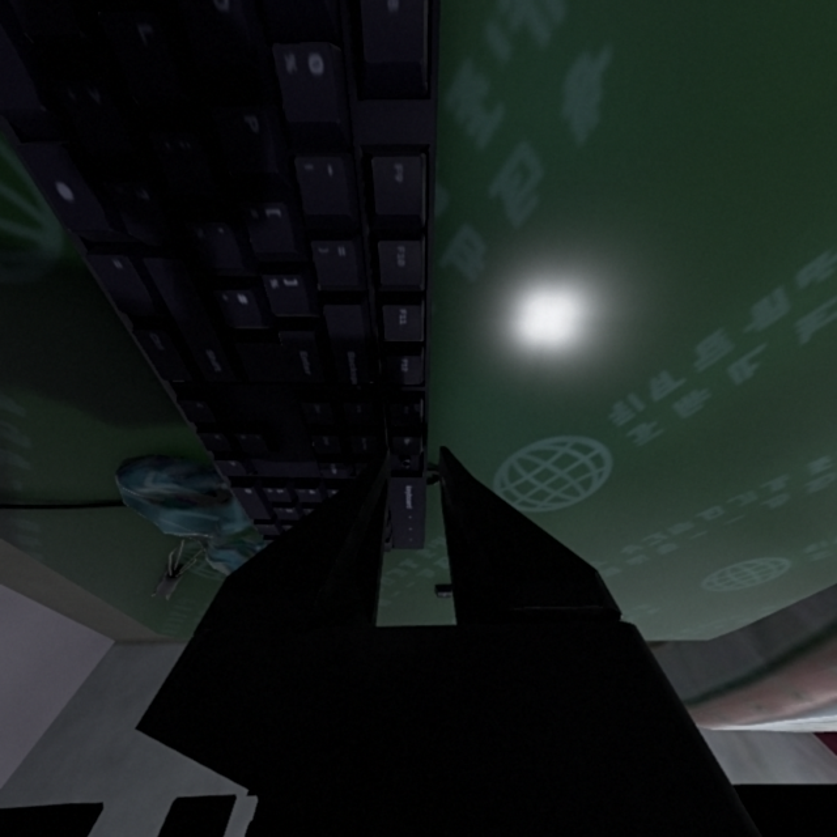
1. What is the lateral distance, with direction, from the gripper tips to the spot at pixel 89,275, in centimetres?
13.7 cm left
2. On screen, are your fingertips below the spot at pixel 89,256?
yes
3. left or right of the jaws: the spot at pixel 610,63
right
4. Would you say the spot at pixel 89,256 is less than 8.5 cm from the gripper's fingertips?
no
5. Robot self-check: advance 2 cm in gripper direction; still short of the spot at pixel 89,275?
yes
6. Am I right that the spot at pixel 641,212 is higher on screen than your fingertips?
yes
